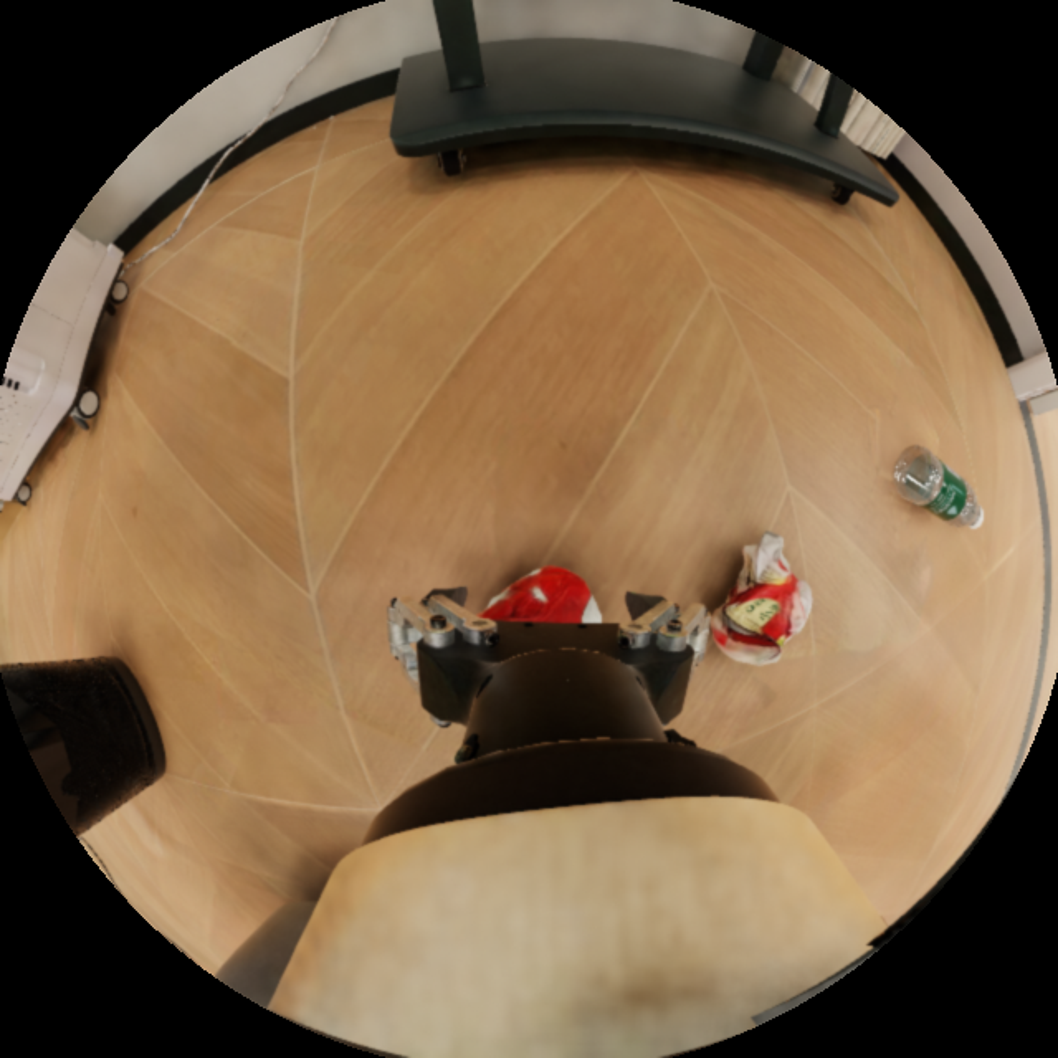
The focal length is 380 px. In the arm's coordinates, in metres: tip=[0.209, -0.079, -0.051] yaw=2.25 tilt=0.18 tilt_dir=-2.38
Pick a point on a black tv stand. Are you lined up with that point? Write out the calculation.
Black tv stand: at (424, 124)
Where the gripper would land: (546, 584)
Offset right in the image ≈ -0.124 m
Offset up in the image ≈ 0.418 m
Image right, in the arm's axes = (cos(yaw), sin(yaw)) = (cos(2.25), sin(2.25)) = (-0.628, 0.778)
Image up, in the arm's axes = (-sin(yaw), cos(yaw)) = (-0.778, -0.628)
Move = offset right × image right + offset up × image up = -0.124 × (-0.628, 0.778) + 0.418 × (-0.778, -0.628) = (-0.247, -0.359) m
Goal = tip + move = (0.209, -0.079) + (-0.247, -0.359) = (-0.038, -0.438) m
Length of the move = √((-0.247)² + (-0.359)²) = 0.436 m
Lined up (within 0.02 m)? 0.436 ≥ 0.02, so no
